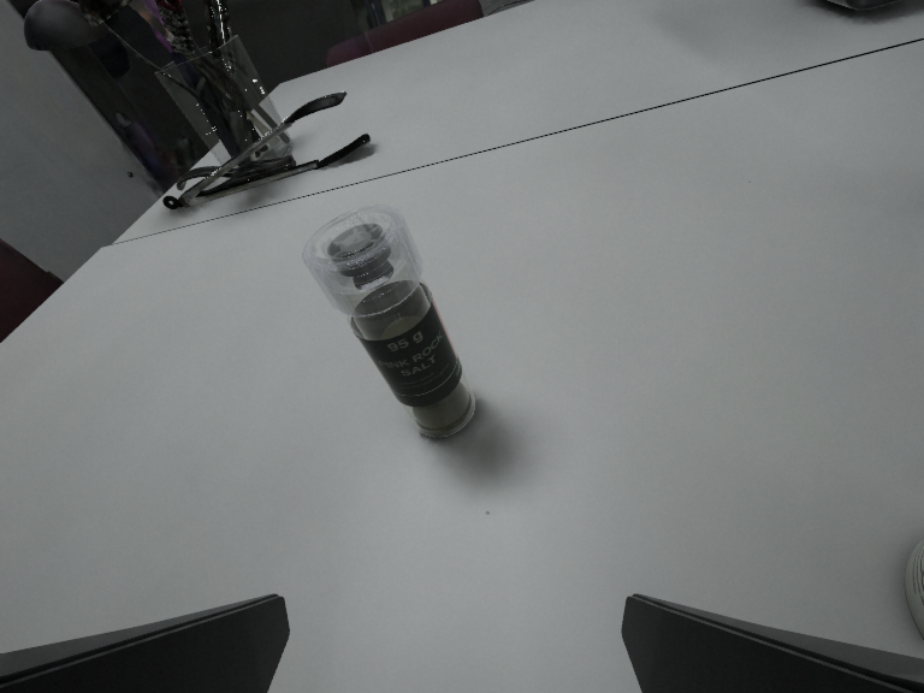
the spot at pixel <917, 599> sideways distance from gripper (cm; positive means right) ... +16.2
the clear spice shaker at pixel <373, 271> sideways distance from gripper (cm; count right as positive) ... -3.4
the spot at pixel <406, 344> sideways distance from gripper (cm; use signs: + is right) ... -2.5
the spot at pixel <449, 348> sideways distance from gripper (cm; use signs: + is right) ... -0.5
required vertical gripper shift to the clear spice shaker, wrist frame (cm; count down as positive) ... -5.8
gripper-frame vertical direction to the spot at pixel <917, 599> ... down
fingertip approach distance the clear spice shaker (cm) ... 10.6
